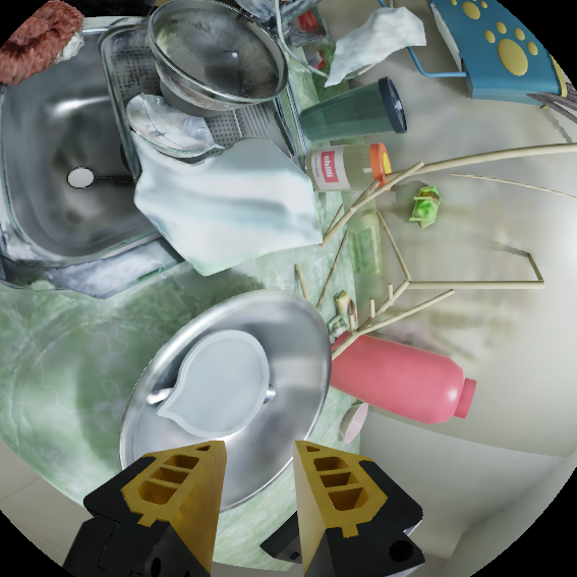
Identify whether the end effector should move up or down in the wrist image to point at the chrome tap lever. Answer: Up.
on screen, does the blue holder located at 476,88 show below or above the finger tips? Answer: Above.
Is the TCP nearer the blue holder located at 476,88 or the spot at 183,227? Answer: The spot at 183,227.
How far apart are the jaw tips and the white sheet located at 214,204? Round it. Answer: About 8 inches.
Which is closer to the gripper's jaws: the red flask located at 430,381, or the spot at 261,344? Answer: The spot at 261,344.
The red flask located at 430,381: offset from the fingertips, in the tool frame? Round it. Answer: Right: 10 inches, down: 4 inches, forward: 8 inches.
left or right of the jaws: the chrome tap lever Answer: Left.
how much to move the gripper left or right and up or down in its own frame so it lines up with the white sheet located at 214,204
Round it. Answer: Left: 2 inches, up: 5 inches.
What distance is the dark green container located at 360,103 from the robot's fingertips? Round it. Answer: About 14 inches.
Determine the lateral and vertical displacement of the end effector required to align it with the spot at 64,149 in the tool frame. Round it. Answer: Left: 12 inches, up: 10 inches.
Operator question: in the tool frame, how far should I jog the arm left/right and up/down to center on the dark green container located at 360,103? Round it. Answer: Right: 5 inches, up: 11 inches.
